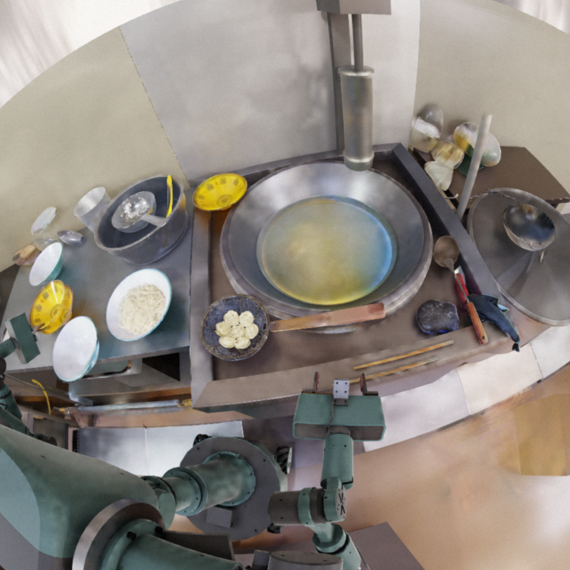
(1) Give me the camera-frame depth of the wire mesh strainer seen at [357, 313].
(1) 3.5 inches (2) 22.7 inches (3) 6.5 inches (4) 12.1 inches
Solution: (2) 22.7 inches
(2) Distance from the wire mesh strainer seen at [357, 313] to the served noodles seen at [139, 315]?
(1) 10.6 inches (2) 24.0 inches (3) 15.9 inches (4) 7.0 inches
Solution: (2) 24.0 inches
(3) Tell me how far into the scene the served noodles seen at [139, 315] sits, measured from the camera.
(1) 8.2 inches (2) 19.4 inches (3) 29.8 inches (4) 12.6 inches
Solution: (3) 29.8 inches
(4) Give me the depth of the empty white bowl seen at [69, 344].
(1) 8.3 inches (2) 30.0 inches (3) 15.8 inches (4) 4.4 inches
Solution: (2) 30.0 inches
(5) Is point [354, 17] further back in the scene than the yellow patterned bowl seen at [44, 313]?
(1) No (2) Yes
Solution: (1) No
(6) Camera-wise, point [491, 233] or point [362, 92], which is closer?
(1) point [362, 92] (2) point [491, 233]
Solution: (1) point [362, 92]
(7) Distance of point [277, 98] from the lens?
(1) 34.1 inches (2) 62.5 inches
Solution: (1) 34.1 inches
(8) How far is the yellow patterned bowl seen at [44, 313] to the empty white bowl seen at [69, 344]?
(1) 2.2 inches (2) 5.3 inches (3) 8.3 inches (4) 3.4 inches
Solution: (3) 8.3 inches
